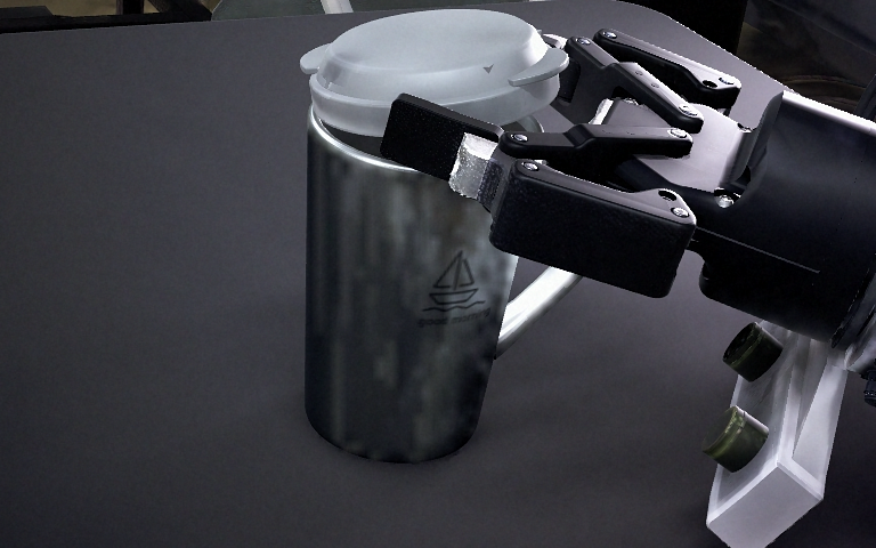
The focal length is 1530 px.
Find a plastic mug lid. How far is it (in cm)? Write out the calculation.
Position in the image: (391, 53)
Opposite edges: (309, 81), (568, 59)
Span in the image = √((568 − 309)² + (81 − 59)²) = 260 px
True span ≈ 8.9 cm
Depth = focal length × true span / span in the image = 1530 × 8.9 / 260 = 52.4 cm
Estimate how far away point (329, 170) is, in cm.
52.5
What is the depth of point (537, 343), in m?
0.667
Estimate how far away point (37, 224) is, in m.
0.706
